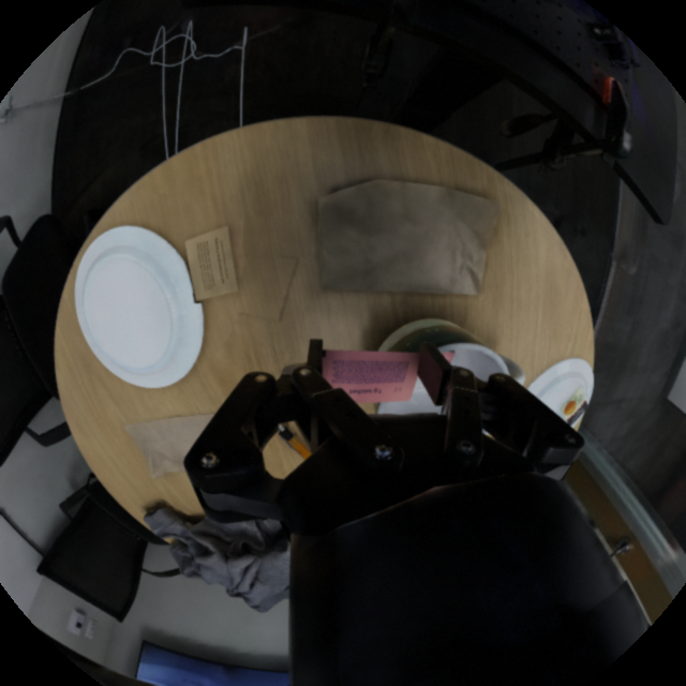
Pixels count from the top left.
Question: For the log: distance between the brown napkin at <382, 235> and the small paper packet at <206, 282> in centimeters? Use a full sentence.
Answer: From the brown napkin at <382, 235> to the small paper packet at <206, 282> it is 16.9 cm.

Question: What distance separates the black mesh chair at <103, 531> from the camera in centimeters? Use a full sentence.
Answer: Seen from the camera, the black mesh chair at <103, 531> lies at a depth of 77.6 cm.

Question: How much distance separates the camera from the brown napkin at <382, 235> in centimeters? Use a full sentence.
Answer: Measured from the camera, the brown napkin at <382, 235> is 24.4 cm away.

Question: Compare point <599, 477> with the small paper packet at <206, 282>: which one is closer to the camera? Use a full sentence.
Answer: Measured from the camera, the closer of point <599, 477> and the small paper packet at <206, 282> is the small paper packet at <206, 282>.

Question: Range to the white plate at <149, 298> in centimeters? Use a full sentence.
Answer: Along the camera's viewing axis, the white plate at <149, 298> is 23.9 cm out.

